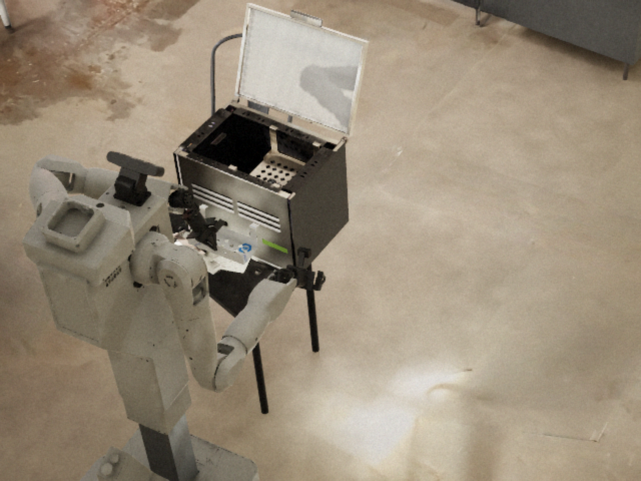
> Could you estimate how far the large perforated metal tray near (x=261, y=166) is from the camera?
It's 4.43 m away.
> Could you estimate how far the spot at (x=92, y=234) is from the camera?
It's 3.34 m away.
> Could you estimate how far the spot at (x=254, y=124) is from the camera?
It's 4.45 m away.
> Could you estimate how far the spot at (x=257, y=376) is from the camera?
It's 4.73 m away.
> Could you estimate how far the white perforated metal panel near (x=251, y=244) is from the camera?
It's 4.21 m away.
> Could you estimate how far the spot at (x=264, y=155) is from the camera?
It's 4.54 m away.
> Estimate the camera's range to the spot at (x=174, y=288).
I'd estimate 3.49 m.
